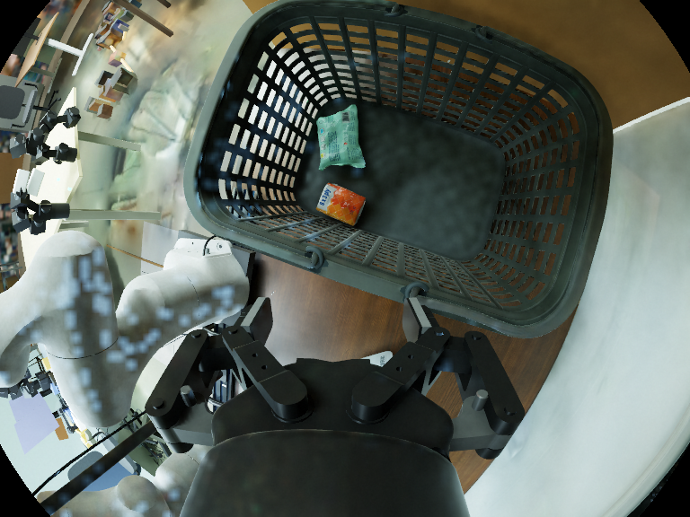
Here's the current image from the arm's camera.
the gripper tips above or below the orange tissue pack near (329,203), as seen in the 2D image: below
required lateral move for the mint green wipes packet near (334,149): left
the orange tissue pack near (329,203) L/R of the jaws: left
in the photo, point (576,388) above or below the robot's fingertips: below
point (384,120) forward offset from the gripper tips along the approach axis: 35cm
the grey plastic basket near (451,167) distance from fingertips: 38cm
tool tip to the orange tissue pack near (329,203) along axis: 31cm
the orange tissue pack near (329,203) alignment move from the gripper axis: 2cm to the left, then 3cm up
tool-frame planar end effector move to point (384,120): 8cm to the right, then 18cm up
